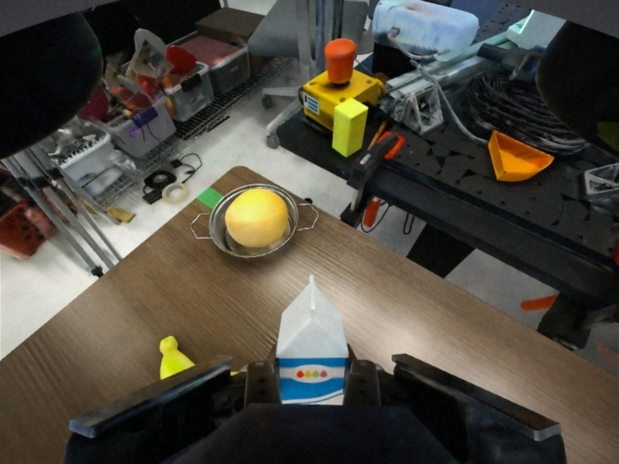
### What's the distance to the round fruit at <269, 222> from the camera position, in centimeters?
The round fruit at <269, 222> sits about 26.1 centimeters away.

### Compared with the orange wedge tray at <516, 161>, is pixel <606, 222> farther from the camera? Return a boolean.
False

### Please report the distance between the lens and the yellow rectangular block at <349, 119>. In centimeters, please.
Close to 30.6 centimeters.

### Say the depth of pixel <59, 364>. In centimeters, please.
That's 24.8 centimeters.

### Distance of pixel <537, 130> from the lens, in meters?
It's 0.300 meters away.

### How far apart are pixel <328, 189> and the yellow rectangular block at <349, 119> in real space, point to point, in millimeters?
approx 960 millimeters

